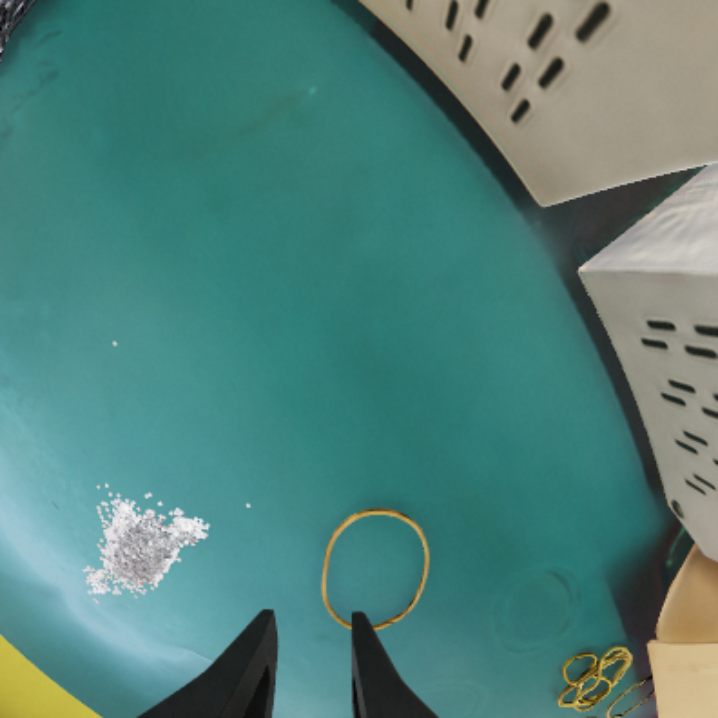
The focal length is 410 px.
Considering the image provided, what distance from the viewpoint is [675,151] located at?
0.04m

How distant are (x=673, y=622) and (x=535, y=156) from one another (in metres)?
0.14

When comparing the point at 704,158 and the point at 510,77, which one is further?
the point at 510,77

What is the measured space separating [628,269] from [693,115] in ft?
0.13

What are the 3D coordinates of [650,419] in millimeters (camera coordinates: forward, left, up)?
(90, -79, -14)

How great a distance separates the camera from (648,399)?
3.40 inches

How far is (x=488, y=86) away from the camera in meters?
0.07

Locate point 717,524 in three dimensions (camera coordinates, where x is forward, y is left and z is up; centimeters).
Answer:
(7.3, -9.7, -4.0)

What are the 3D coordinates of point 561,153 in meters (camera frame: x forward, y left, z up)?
(0.062, -0.037, 0.038)

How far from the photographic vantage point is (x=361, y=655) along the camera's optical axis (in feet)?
0.21

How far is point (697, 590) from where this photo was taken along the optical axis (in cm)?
8.7

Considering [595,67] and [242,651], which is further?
[242,651]

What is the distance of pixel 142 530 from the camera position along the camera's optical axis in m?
0.11

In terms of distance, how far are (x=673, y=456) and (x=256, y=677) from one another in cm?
11.6

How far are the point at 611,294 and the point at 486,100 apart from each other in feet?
0.16

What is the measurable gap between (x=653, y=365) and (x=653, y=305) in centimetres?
1.9

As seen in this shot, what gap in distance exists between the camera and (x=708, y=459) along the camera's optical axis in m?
0.07

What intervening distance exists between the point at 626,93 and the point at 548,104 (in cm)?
1.8

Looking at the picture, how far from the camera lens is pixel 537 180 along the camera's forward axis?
0.08 metres

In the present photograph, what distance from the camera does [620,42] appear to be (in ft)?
0.11
